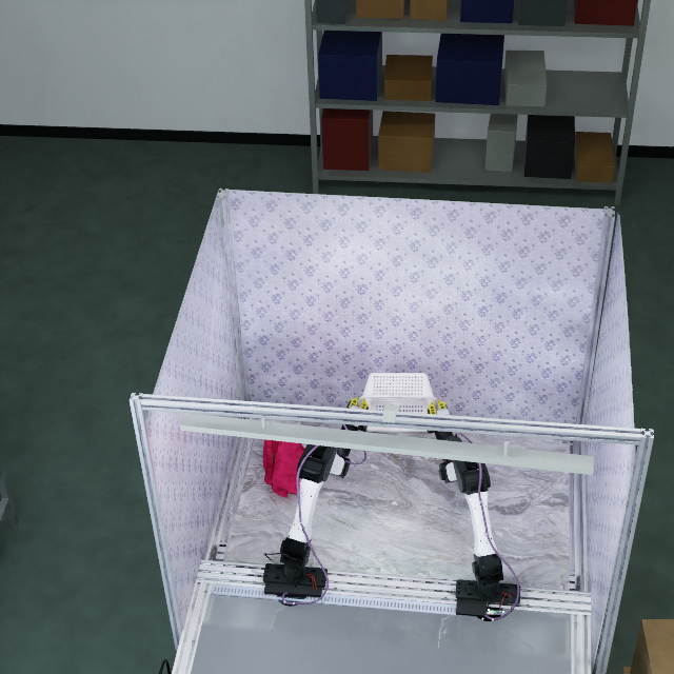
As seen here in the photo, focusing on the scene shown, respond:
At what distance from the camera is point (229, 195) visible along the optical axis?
4131mm

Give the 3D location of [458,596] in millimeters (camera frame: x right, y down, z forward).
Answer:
(379, 808, 4037)

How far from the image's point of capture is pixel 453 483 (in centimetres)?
440.8

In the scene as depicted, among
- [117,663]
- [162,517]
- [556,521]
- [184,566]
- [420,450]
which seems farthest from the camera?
[117,663]

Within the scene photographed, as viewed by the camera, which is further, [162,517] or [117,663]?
[117,663]

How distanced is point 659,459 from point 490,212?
6.354 ft

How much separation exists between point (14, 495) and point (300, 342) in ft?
5.478

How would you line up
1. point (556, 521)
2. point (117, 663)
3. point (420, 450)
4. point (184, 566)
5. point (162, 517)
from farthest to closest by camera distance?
1. point (117, 663)
2. point (556, 521)
3. point (184, 566)
4. point (162, 517)
5. point (420, 450)

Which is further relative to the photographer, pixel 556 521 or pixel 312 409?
pixel 556 521

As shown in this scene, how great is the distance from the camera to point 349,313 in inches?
173.34

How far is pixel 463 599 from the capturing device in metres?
4.041

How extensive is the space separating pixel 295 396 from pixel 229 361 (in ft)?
1.164

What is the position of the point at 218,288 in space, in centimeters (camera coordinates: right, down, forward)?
(-38.4, -15.9, 420.0)

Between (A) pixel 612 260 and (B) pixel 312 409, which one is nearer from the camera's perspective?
(B) pixel 312 409

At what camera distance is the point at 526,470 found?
4446 mm

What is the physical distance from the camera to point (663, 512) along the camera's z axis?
208.51 inches

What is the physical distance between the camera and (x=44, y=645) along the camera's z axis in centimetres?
489.2

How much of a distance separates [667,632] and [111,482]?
250.5 centimetres

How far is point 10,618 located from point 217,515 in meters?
1.142

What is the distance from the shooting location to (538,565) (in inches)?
163.22

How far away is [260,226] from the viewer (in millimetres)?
4201

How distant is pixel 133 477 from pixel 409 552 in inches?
67.43

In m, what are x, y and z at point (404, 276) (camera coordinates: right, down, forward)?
(0.224, -0.199, 4.267)
